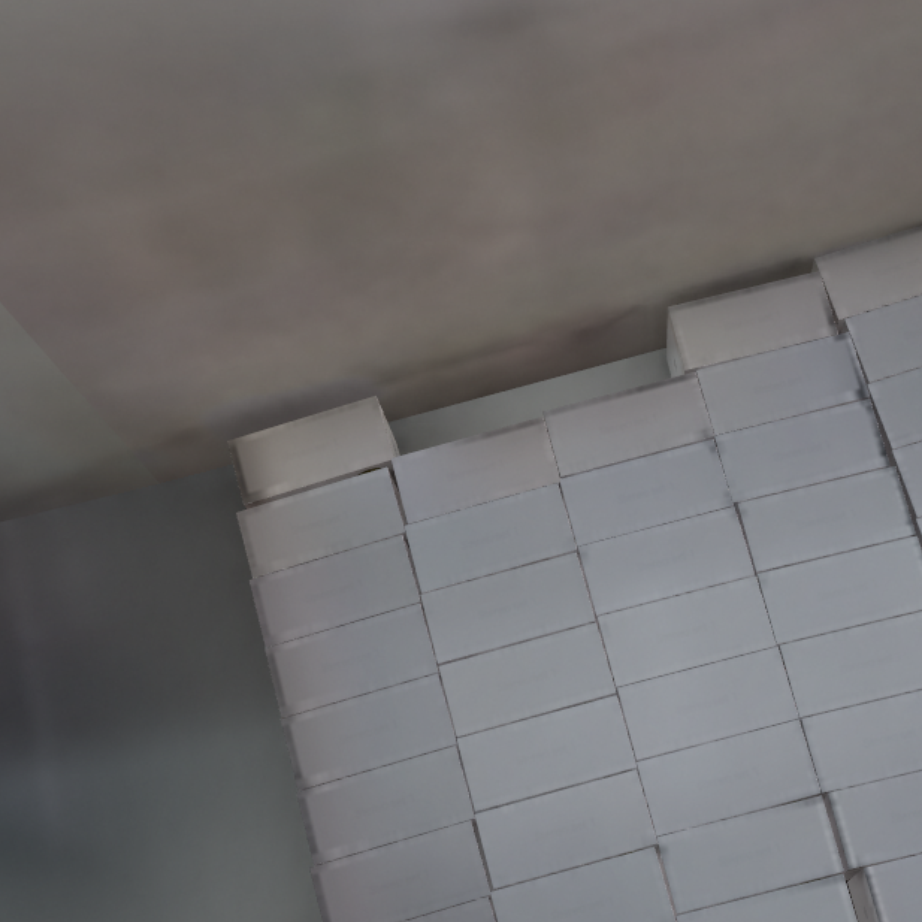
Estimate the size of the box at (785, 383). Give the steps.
Physical span: about 10.2 cm
Endpoints: (705, 404), (860, 364)
Span in the image = sqrt((860 - 705)^2 + (404 - 364)^2) = 160 px
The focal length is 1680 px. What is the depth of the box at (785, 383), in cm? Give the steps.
Depth = focal length * physical span / span in the image = 1680 * 10.2 / 160 = 107.1 cm
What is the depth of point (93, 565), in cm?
117.4
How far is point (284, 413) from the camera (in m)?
1.126
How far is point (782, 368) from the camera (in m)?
1.079
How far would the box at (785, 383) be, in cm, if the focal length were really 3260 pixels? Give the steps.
Depth = focal length * physical span / span in the image = 3260 * 10.2 / 160 = 207.8 cm
